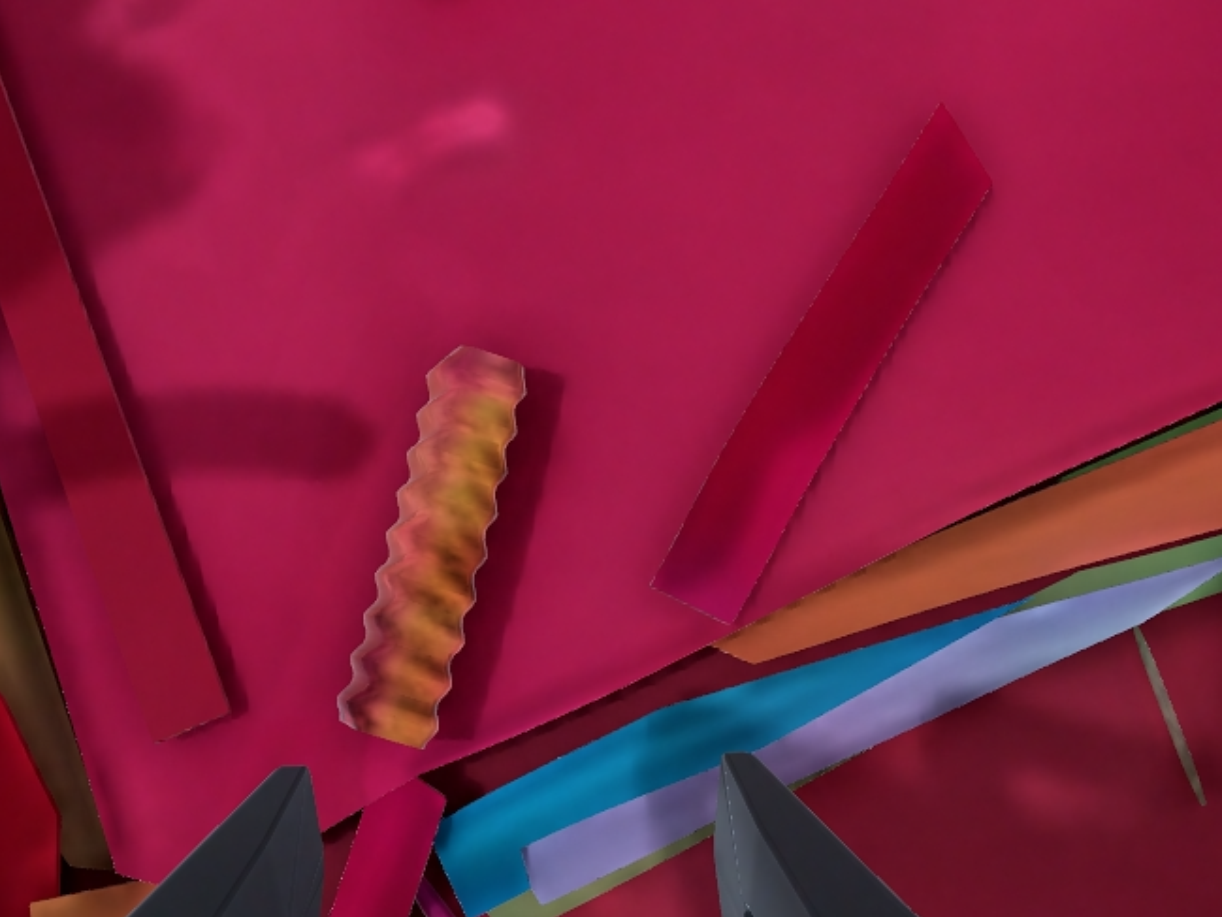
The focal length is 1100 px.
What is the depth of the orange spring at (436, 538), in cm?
16.8
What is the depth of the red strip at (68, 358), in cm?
18.1
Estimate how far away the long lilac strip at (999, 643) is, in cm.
17.7
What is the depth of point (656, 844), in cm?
17.7
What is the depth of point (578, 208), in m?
0.19
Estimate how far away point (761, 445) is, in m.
0.18
